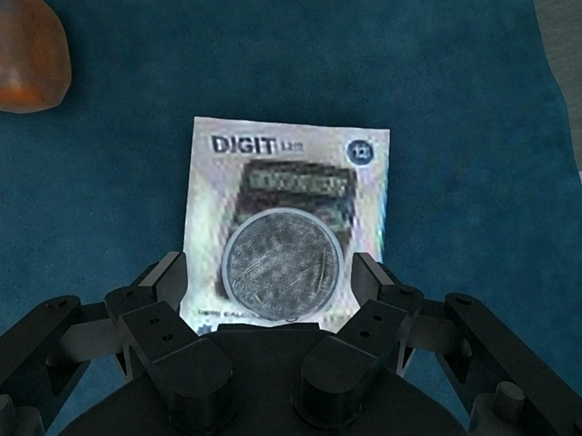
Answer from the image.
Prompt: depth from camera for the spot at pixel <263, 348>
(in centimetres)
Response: 7.7 centimeters

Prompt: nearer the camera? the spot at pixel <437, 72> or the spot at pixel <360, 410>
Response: The spot at pixel <360, 410>

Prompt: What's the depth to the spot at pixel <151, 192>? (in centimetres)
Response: 20.5 centimeters

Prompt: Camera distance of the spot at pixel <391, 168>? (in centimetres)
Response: 21.4 centimeters

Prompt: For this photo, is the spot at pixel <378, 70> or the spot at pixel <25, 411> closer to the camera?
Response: The spot at pixel <25, 411>

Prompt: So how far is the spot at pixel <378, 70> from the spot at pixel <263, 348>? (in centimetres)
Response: 20.9 centimeters

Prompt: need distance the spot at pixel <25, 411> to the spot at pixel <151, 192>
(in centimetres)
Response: 15.8 centimeters

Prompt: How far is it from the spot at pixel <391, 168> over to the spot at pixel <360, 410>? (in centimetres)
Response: 18.3 centimeters

